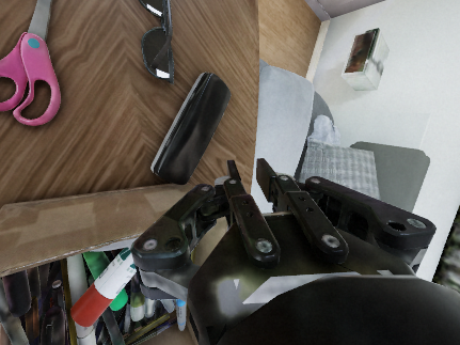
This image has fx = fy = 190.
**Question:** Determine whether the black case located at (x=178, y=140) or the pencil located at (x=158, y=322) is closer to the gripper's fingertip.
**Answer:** the black case

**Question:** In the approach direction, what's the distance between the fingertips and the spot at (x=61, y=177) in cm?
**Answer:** 4.0 centimetres

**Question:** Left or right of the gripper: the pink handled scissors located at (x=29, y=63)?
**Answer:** left

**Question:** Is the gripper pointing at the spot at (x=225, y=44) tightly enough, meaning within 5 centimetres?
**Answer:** no

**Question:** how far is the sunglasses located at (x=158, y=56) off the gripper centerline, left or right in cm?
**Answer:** left: 8.3 centimetres

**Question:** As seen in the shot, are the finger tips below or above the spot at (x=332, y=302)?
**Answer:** above

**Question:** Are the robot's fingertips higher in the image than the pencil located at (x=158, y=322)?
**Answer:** yes

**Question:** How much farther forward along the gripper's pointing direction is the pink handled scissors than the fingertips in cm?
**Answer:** 4.5 centimetres

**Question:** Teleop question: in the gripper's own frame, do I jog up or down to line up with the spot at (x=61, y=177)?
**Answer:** down

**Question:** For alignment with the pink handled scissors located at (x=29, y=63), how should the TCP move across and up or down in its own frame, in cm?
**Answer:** left: 19.2 centimetres, up: 9.0 centimetres

